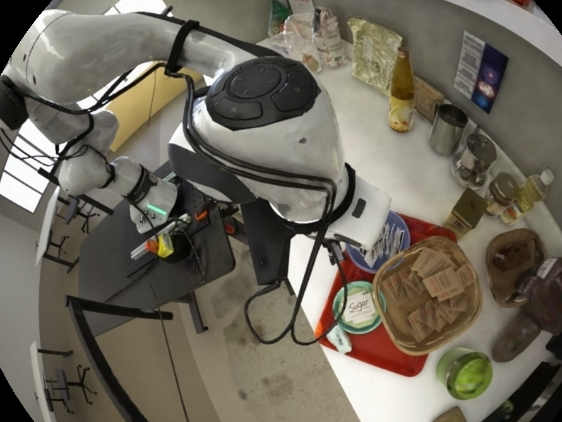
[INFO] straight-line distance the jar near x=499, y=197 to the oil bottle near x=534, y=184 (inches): 3.9
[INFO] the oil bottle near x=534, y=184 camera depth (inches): 9.9
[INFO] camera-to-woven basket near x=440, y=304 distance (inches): 13.0
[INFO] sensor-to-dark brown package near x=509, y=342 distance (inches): 9.3
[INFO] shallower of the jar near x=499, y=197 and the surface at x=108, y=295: jar near x=499, y=197
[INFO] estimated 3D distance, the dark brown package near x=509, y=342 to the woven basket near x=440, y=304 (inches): 8.9
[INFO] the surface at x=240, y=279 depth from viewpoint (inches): 62.0
